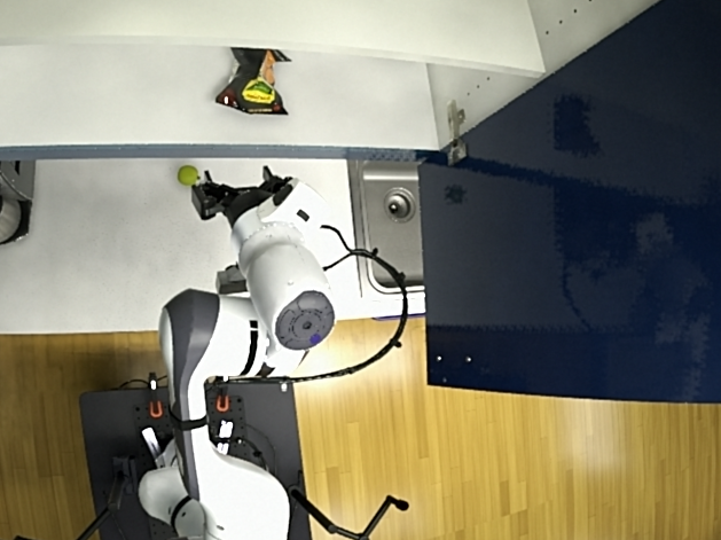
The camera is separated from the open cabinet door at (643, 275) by 56 cm.
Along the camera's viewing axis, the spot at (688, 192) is 49 cm out.
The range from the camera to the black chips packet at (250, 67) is 86 cm.
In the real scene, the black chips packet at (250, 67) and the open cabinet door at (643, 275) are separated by 68 cm, point to point.
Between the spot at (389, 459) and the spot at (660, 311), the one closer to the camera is the spot at (660, 311).
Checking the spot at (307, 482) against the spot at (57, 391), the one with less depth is the spot at (57, 391).
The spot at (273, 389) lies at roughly 151 cm from the camera.
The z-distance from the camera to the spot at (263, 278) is 58 cm.
